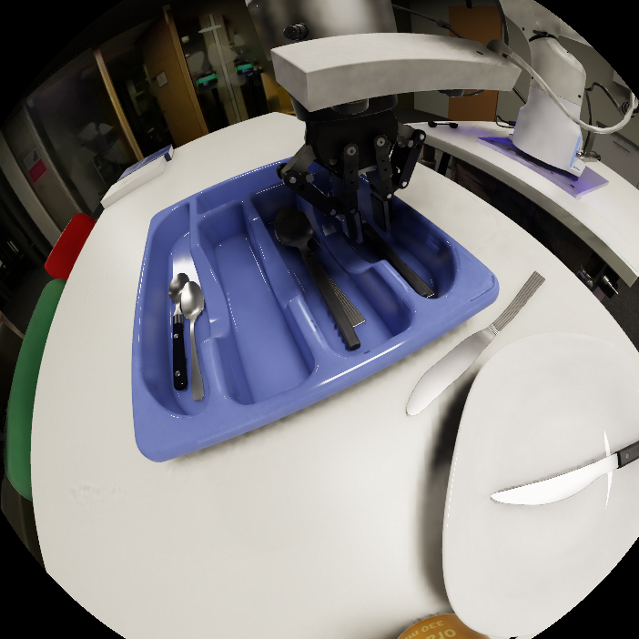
Verify: the small spoon near (195, 293) has smaller depth from the camera than the ribbed knife near (461, 360). Yes or no? Answer: no
How far is the black-handled teaspoon near (177, 373) from me, looking through this camera? Answer: 19.5 cm
Any idea how far the ribbed knife near (461, 360) is from the small spoon near (195, 293)? Answer: 25.5 cm
Which is farther from the spot the photo was taken from, the point at (242, 160) or the white book near (126, 184)? Answer: the white book near (126, 184)
